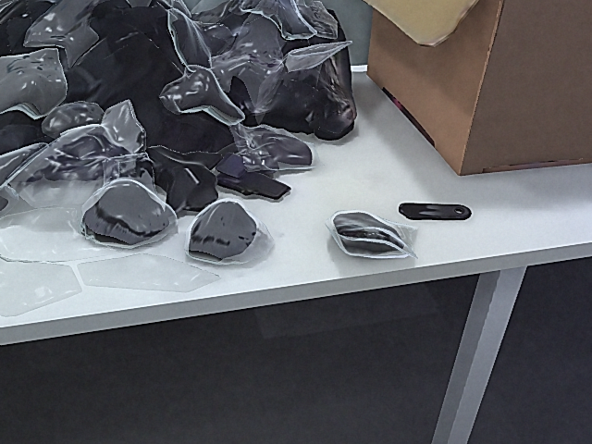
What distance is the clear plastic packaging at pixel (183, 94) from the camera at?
Roughly 0.89 meters.
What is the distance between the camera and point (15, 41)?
Roughly 0.89 meters.
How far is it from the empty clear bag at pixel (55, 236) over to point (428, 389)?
Roughly 1.09 meters.
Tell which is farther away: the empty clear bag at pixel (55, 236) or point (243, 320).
Point (243, 320).
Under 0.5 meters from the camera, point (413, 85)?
No.
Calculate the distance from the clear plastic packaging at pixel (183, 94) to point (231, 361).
Roughly 0.89 meters.
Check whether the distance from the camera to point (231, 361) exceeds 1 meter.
Yes.
